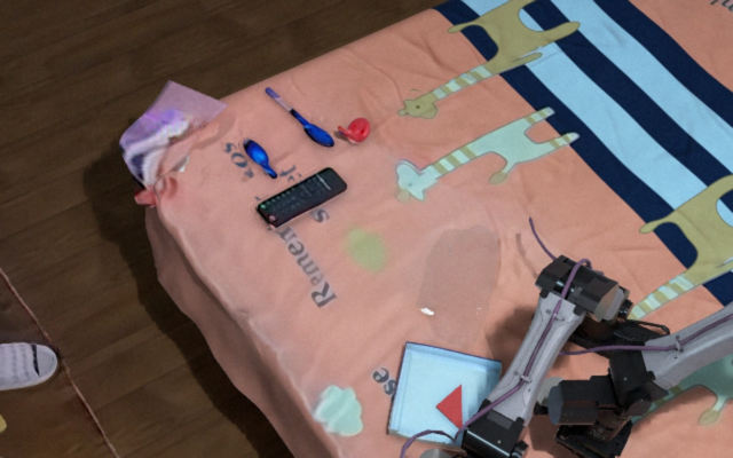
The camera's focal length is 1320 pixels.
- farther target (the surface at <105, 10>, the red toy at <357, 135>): the surface at <105, 10>
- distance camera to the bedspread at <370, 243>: 2.35m
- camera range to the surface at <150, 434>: 2.61m
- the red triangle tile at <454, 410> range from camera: 2.15m
